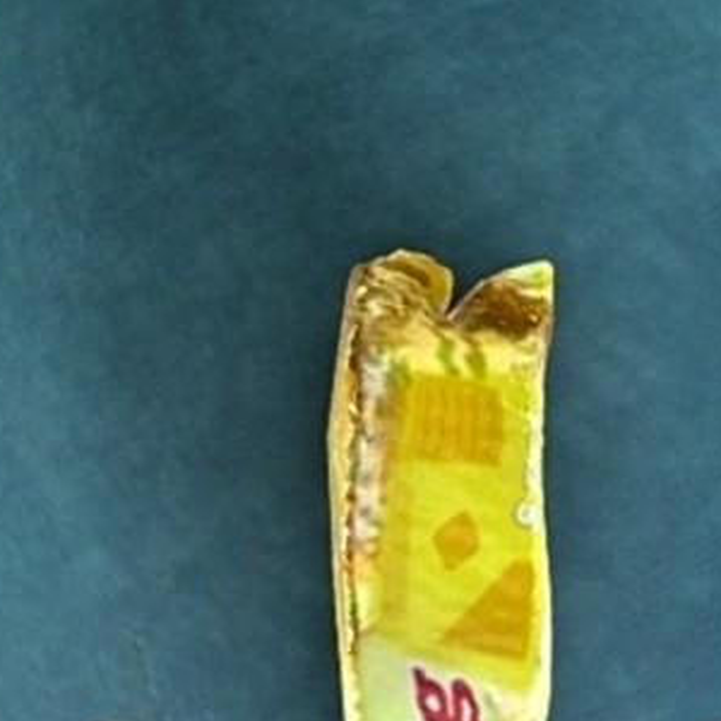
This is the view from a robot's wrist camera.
Give me the range from the camera to the yellow snack packet at x=465, y=477. [inches] Round it.
5 inches
Is it more than 20 inches from the camera to pixel x=450, y=37?
no
Distance of pixel x=10, y=700 from the lens? [inches] Round it.
7 inches
Order pixel x=599, y=705 and pixel x=128, y=171 by distance to the camera: which is closest?
pixel x=599, y=705
Kindly provide the distance between the yellow snack packet at x=465, y=477 and pixel x=450, y=37. [inches] Round it.
6 inches
What's the z-distance of pixel x=260, y=561 from the camera? [inches] Round it.
7 inches
Could you check if pixel x=282, y=465 is closer to the camera than 16 inches?
yes
